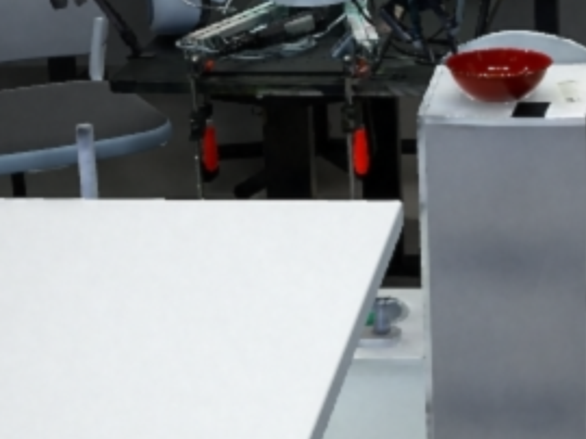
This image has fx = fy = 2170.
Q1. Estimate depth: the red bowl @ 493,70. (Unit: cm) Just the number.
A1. 328

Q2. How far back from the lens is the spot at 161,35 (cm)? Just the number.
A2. 399

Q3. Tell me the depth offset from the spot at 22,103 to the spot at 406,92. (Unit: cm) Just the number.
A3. -86

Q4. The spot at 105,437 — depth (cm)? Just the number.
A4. 152

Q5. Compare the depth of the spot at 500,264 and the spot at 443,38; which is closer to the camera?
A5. spot at 500,264

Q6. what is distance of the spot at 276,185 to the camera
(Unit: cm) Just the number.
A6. 377

